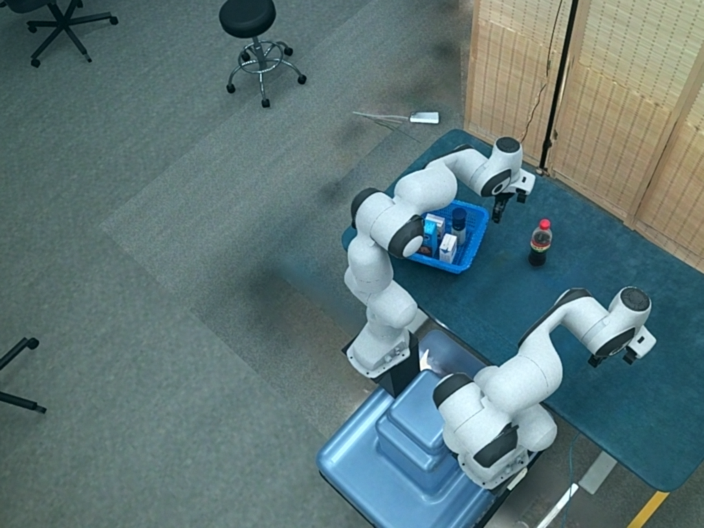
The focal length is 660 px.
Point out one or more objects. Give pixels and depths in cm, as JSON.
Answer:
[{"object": "soda bottle", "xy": [539, 254], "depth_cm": 224.3}, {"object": "white carton", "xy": [446, 256], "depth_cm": 231.4}]

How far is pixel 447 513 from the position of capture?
228.4cm

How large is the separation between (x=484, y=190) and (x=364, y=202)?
1.311 feet

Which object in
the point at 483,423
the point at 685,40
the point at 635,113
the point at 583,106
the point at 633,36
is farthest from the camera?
the point at 583,106

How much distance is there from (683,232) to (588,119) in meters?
0.650

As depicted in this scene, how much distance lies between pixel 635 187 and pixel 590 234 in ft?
2.756

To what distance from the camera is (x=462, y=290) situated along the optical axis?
231.4 centimetres

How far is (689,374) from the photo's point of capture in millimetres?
2072

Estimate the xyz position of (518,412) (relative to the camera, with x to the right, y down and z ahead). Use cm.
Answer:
(35.3, 31.5, 141.0)

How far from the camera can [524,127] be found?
10.889 ft

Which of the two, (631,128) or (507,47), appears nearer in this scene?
(631,128)

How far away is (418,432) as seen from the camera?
6.745 feet

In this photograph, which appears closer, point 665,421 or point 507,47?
point 665,421

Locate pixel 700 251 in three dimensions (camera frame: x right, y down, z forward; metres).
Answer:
(1.536, -0.053, 2.924)

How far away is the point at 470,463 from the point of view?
77.81 inches

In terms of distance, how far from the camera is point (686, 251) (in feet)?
9.849

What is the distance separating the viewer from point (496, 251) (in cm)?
237.5

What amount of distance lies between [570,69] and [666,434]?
1.586 metres
